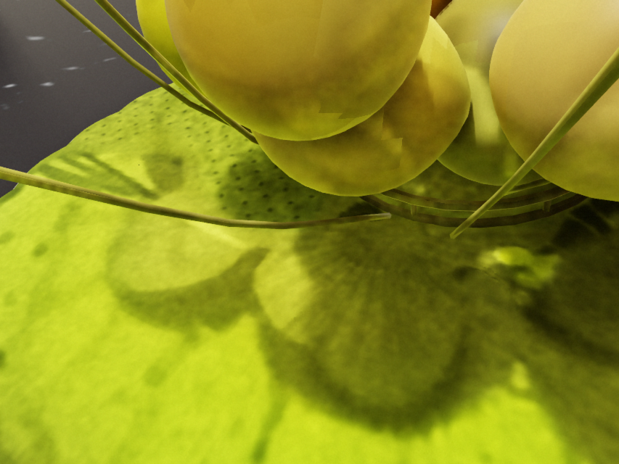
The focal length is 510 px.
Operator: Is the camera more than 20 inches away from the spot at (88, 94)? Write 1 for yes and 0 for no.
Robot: 0
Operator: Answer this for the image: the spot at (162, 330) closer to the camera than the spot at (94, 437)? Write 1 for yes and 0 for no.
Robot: 0
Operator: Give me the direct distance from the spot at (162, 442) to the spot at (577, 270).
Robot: 4.5 inches.
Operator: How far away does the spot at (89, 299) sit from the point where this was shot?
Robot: 6.3 inches.
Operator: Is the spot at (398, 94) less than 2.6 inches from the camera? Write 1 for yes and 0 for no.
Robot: 0
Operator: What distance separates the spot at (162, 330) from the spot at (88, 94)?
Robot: 6.9 inches.
